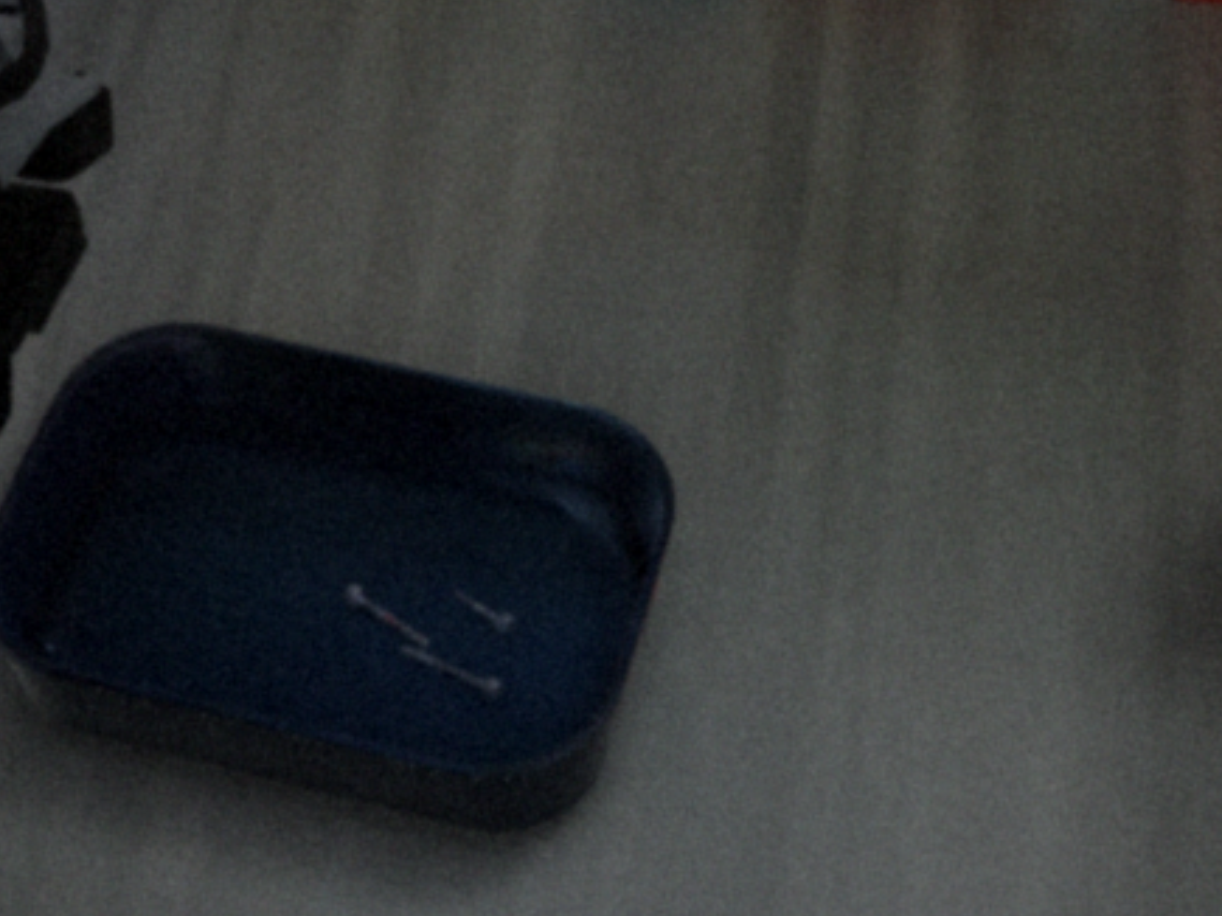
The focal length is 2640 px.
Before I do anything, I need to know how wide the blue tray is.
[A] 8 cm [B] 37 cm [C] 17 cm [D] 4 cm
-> C
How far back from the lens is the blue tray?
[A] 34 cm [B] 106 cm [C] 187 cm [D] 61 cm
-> B
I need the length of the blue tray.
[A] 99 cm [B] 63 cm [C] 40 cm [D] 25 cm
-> D
